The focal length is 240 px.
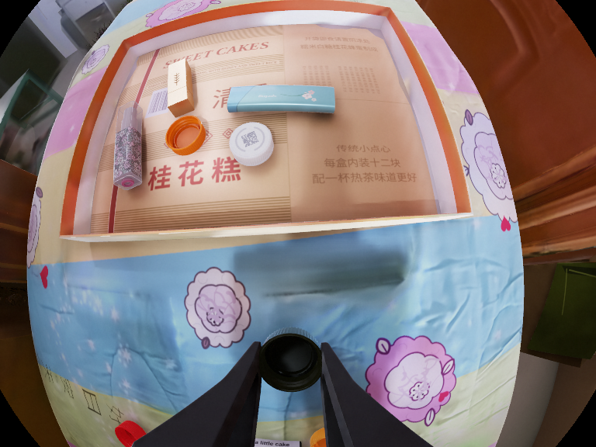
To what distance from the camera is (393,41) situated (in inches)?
6.89

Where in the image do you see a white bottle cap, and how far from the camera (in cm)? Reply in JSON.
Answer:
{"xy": [251, 140], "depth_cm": 14.8}

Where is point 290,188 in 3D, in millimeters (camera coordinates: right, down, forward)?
(-5, -23, 155)

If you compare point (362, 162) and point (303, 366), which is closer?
point (303, 366)

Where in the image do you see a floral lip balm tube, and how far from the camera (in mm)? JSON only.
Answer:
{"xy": [123, 150], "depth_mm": 141}

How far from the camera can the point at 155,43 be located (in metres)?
0.18

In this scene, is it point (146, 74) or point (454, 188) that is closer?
point (454, 188)

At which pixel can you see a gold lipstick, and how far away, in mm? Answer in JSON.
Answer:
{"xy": [182, 95], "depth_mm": 152}

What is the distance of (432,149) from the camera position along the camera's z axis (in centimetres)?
15.5

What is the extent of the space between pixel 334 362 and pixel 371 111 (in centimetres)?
17.5

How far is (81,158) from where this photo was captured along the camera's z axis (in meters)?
0.14

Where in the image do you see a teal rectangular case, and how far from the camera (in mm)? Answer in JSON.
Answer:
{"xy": [305, 93], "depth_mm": 158}

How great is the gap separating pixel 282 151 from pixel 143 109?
0.15 metres

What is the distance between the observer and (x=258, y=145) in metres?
0.15

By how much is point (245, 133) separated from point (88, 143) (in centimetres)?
15.7

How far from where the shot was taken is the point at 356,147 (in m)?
0.16

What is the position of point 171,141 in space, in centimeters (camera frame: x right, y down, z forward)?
(-9.9, -6.4, 15.7)

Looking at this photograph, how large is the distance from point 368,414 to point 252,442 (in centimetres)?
5.8

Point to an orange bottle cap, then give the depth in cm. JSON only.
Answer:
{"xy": [180, 136], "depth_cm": 16.2}

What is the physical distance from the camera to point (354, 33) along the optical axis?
0.19 metres

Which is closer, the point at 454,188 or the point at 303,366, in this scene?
the point at 303,366

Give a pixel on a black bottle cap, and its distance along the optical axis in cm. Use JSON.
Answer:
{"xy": [283, 353], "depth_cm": 10.6}

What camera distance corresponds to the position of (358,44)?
0.18 metres
